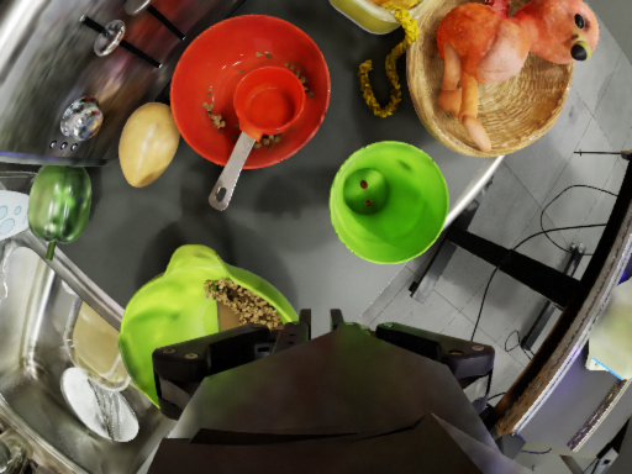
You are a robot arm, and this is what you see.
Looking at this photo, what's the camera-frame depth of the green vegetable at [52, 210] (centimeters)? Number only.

24.9

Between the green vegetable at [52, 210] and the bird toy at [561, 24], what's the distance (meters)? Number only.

0.513

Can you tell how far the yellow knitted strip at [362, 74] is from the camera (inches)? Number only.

11.3

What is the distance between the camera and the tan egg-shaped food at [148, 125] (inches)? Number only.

9.6

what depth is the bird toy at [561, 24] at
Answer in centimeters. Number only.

17.6

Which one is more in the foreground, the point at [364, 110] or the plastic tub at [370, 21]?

plastic tub at [370, 21]

